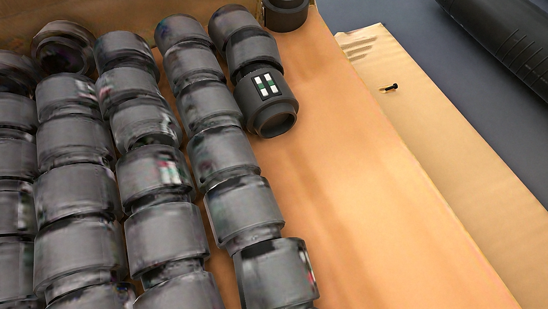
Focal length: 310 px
Query: Say which is more distant from the camera: the point at (524, 51) or the point at (42, 282).
A: the point at (42, 282) B: the point at (524, 51)
Result: B
Query: Range to the grey cylinder @ (242, 200)?
A: 0.198 m B: 0.109 m C: 0.359 m
Result: B
Query: Of the two, the point at (493, 97) and the point at (69, 122), which is closest to the camera?
A: the point at (69, 122) B: the point at (493, 97)
Result: A
Query: Depth to the point at (453, 147), please.
A: 0.577 m B: 0.326 m C: 0.184 m D: 0.104 m
Result: C
Query: If I drew a straight line from the grey cylinder @ (242, 200) to the point at (493, 97), how long would it be?
A: 0.312 m B: 0.208 m
Result: B
Query: For my depth test, please say which of the point at (393, 97) and the point at (293, 302) is the farther object.
A: the point at (393, 97) B: the point at (293, 302)
Result: A
Query: What's the spatial distance between the point at (393, 97) and the point at (293, 302)?
A: 0.154 m B: 0.434 m C: 0.258 m
Result: A
